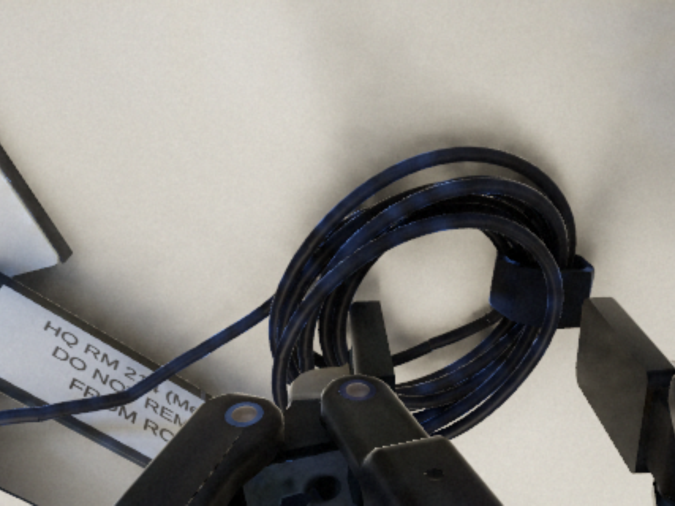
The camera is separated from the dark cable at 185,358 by 19 cm.
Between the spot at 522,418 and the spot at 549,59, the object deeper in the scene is the spot at 522,418.
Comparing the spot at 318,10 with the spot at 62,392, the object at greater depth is the spot at 62,392.
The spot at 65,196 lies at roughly 21 cm from the camera.
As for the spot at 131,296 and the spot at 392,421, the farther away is the spot at 131,296.
